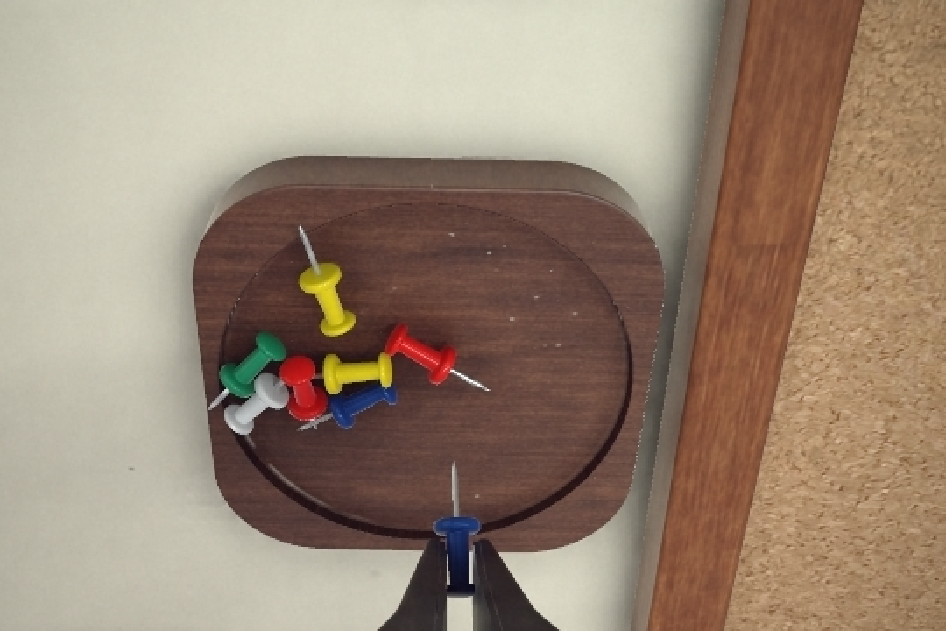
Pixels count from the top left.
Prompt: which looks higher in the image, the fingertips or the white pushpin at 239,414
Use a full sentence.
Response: In the image, the white pushpin at 239,414 appears higher than the fingertips.

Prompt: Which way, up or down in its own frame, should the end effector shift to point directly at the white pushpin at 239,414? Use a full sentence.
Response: For pointing at the white pushpin at 239,414, the required vertical shift in the gripper frame is up.

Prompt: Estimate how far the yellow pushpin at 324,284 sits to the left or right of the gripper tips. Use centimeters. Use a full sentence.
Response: Taken left-right from the claw, the yellow pushpin at 324,284 is located 2.4 cm to the left.

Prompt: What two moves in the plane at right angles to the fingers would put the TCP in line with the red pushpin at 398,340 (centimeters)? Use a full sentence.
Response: Pointing the fingers straight at the red pushpin at 398,340 calls for a shift of 1.1 cm to the left and 3.6 cm up.

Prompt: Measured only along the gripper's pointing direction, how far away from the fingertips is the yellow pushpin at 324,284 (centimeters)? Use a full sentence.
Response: Ignoring sideways offset, the yellow pushpin at 324,284 is ahead of the fingertips along the gripper's pointing direction by 1.8 cm.

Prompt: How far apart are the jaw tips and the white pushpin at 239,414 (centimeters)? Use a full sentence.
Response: The gap between the jaw tips and the white pushpin at 239,414 is about 5.9 cm.

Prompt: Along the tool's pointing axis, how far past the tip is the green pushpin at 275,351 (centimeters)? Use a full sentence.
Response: The remaining forward travel before the fingers are even with the green pushpin at 275,351 is 2.7 cm.

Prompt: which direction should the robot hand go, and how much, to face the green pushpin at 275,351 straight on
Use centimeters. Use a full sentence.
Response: To center the green pushpin at 275,351 on the tool axis, the gripper moves 3.5 cm to the left and 3.3 cm up.

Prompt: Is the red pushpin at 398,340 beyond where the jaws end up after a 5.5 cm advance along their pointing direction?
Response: No

